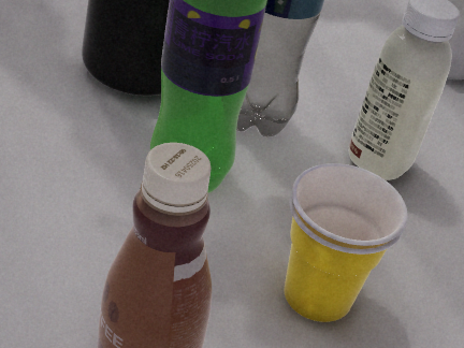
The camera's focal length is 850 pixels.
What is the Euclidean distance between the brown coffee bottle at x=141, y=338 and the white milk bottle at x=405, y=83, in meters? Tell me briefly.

Looks like 0.297 metres.

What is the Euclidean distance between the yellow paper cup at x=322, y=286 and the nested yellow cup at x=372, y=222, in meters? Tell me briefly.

Looks like 0.057 metres.

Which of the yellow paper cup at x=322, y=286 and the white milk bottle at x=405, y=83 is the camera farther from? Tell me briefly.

The white milk bottle, I'd say.

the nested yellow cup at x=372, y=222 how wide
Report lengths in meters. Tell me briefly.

Just about 0.074 metres.

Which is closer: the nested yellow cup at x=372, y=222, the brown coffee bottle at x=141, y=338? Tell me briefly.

The brown coffee bottle, I think.

